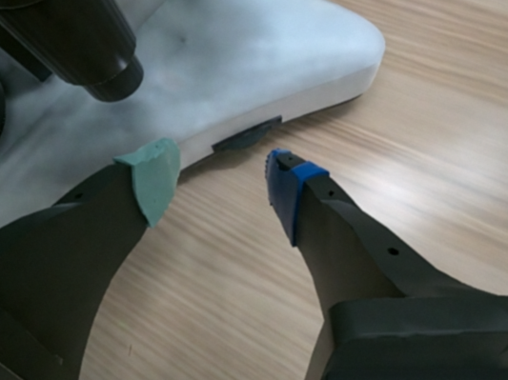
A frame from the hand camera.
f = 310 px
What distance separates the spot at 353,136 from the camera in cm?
I'd say 18.9 centimeters.
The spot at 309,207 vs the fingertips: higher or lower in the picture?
In the picture, the spot at 309,207 appears lower than the fingertips.
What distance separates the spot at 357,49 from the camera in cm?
I'd say 15.5 centimeters.
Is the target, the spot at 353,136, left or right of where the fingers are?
It's right for the spot at 353,136.
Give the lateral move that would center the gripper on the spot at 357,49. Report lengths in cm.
Estimate: 6.6 centimeters right.
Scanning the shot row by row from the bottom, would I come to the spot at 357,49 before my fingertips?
No.
